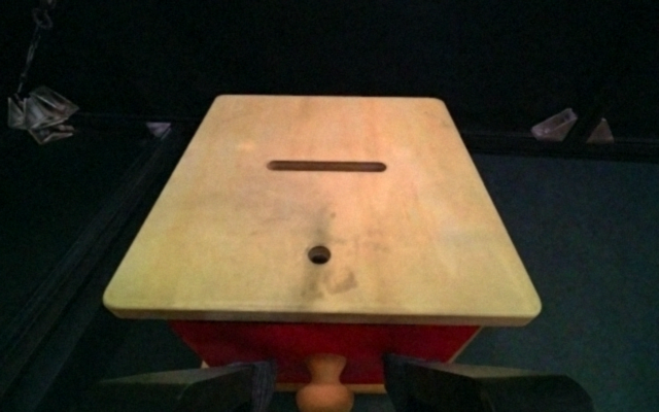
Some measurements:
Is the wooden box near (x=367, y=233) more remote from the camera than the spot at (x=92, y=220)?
No

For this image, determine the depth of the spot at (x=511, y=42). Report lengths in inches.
About 11.0 in

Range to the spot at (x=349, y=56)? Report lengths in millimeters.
About 298 mm

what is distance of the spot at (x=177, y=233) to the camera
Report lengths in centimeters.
About 12.1 cm

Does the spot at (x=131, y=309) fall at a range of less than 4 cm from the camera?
No

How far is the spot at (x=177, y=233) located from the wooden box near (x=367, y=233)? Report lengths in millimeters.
About 76 mm

